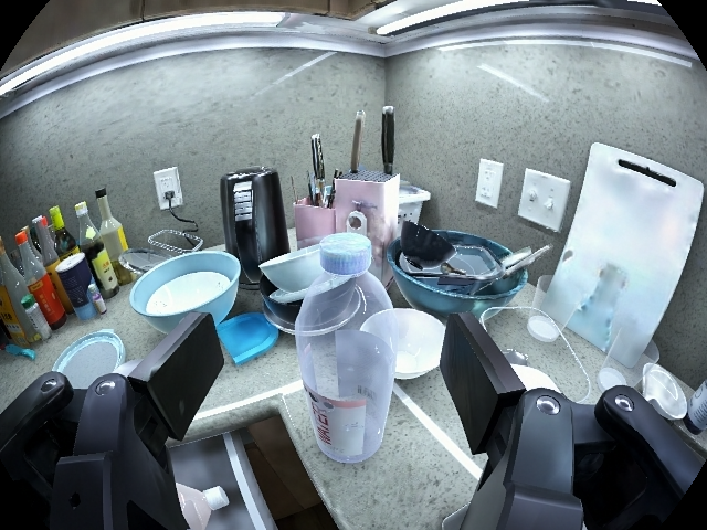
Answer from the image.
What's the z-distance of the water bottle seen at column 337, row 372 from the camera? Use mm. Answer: That's 177mm.
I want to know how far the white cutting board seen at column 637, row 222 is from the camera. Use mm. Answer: 304mm from the camera.
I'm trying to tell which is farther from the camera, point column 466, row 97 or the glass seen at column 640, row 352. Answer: My answer is point column 466, row 97.
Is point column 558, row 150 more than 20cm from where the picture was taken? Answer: Yes
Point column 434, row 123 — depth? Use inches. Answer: It's roughly 28.0in from the lens.
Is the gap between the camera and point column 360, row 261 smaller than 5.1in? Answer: No
